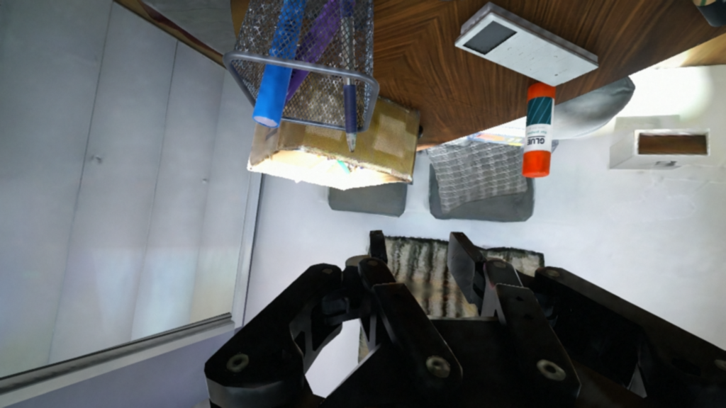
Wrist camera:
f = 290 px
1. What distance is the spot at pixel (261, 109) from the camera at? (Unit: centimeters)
Roughly 20.0 centimeters
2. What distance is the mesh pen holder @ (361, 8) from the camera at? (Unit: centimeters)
Roughly 25.0 centimeters
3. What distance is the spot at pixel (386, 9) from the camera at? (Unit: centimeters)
Roughly 25.4 centimeters
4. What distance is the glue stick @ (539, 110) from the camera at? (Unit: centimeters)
Roughly 32.7 centimeters
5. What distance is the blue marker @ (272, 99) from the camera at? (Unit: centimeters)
Roughly 20.2 centimeters
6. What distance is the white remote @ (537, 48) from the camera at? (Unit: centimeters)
Roughly 25.5 centimeters
